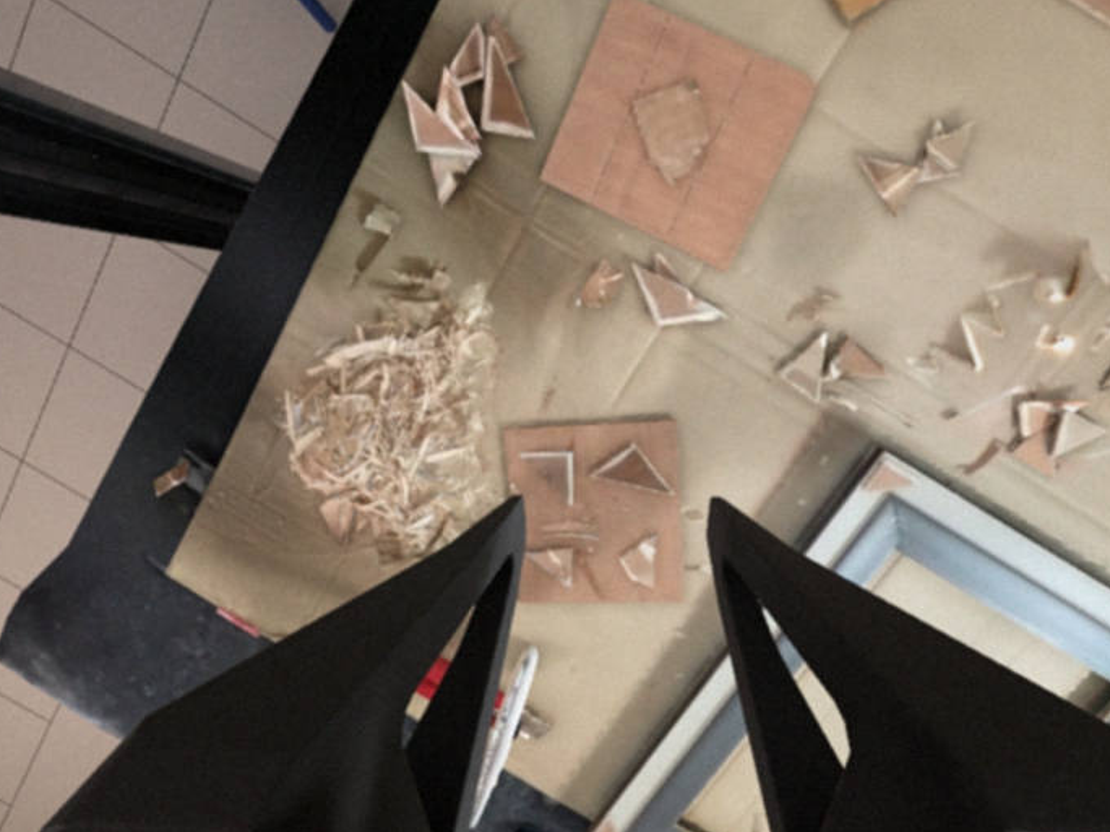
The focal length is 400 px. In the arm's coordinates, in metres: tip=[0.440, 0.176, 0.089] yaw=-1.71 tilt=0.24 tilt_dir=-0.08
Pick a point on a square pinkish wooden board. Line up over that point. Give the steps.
Square pinkish wooden board: pixel (638, 41)
Where the gripper would land: (617, 394)
Gap right in the image ≈ 0.013 m
Gap up in the image ≈ 0.224 m
Image right, in the arm's axes = (cos(yaw), sin(yaw)) = (cos(-1.71), sin(-1.71)) = (-0.139, -0.990)
Image up, in the arm's axes = (-sin(yaw), cos(yaw)) = (0.990, -0.139)
Move = gap right × image right + gap up × image up = 0.013 × (-0.139, -0.990) + 0.224 × (0.990, -0.139) = (0.220, -0.044) m
New position = tip + move = (0.440, 0.176) + (0.220, -0.044) = (0.660, 0.132) m
Distance to move = √(0.220² + (-0.044)²) = 0.224 m
Lined up already (within 0.02 m)? 0.224 ≥ 0.02, so no
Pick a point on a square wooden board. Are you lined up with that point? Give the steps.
Square wooden board: pixel (729, 161)
Where the gripper would land: (617, 394)
Gap right in the image ≈ 0.072 m
Gap up in the image ≈ 0.152 m
Image right, in the arm's axes = (cos(yaw), sin(yaw)) = (cos(-1.71), sin(-1.71)) = (-0.139, -0.990)
Image up, in the arm's axes = (-sin(yaw), cos(yaw)) = (0.990, -0.139)
Move = gap right × image right + gap up × image up = 0.072 × (-0.139, -0.990) + 0.152 × (0.990, -0.139) = (0.140, -0.092) m
New position = tip + move = (0.440, 0.176) + (0.140, -0.092) = (0.580, 0.084) m
Distance to move = √(0.140² + (-0.092)²) = 0.168 m
Lined up (within 0.02 m)? 0.168 ≥ 0.02, so no
